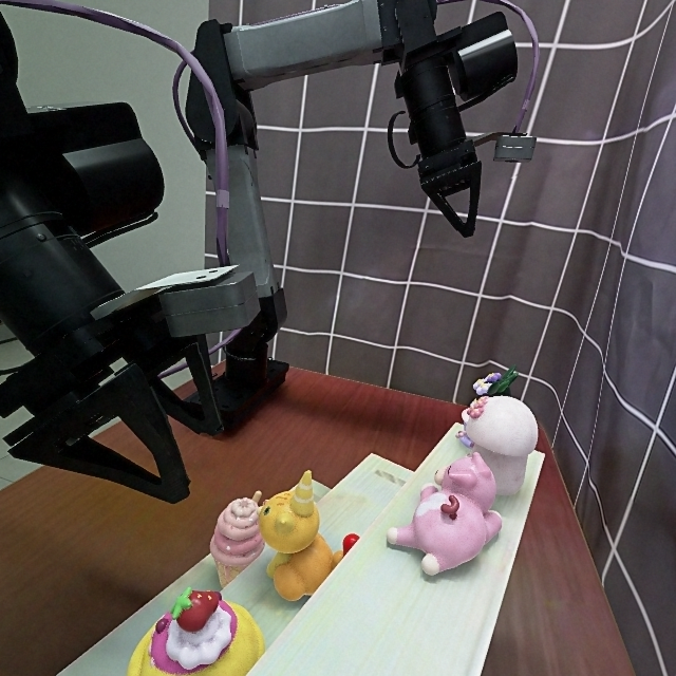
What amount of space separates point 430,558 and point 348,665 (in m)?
0.06

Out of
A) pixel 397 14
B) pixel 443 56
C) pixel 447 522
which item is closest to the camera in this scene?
pixel 447 522

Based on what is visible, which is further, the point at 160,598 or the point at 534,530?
the point at 534,530

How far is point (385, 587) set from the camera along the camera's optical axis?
0.17 metres

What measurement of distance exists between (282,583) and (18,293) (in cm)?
20.1

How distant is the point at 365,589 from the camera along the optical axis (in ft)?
0.56

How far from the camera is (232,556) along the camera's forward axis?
27.6 centimetres

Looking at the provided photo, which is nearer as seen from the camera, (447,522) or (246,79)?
(447,522)

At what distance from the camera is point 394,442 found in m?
0.60

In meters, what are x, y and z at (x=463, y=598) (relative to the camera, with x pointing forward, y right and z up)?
(0.173, 0.053, -0.110)

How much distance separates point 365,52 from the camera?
0.47 metres

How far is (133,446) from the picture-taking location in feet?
1.71

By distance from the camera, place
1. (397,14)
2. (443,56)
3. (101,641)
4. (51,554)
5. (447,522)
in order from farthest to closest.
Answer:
(443,56)
(397,14)
(51,554)
(101,641)
(447,522)

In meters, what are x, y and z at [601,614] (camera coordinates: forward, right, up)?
(0.368, 0.237, -0.248)

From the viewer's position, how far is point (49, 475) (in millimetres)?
454

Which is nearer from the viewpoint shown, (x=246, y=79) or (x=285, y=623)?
(x=285, y=623)

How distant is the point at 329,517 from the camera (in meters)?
0.29

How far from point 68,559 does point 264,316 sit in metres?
0.34

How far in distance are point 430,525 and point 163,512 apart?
13.30 inches

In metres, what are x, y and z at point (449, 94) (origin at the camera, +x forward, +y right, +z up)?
(0.480, 0.130, 0.285)

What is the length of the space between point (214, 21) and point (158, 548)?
1.827ft

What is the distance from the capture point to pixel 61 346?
18.3cm

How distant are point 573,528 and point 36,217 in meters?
0.57
